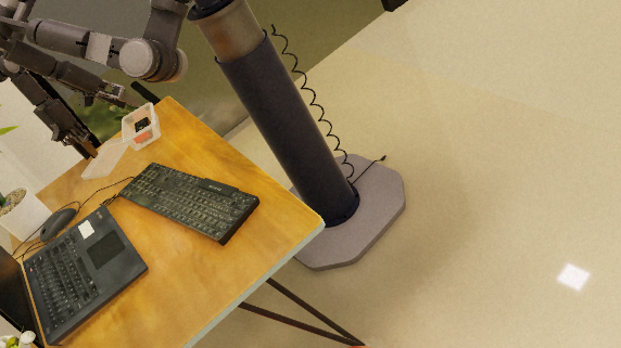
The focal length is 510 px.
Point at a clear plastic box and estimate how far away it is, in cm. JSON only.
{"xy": [137, 115], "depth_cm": 157.6}
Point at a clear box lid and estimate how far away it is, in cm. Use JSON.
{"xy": [93, 169], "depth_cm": 150.7}
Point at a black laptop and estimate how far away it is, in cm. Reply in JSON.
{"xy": [72, 286], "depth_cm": 109.0}
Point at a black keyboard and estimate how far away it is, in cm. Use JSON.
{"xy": [162, 194], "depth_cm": 121.0}
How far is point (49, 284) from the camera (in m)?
1.126
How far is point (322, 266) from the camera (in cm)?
174.7
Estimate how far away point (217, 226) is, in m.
1.032
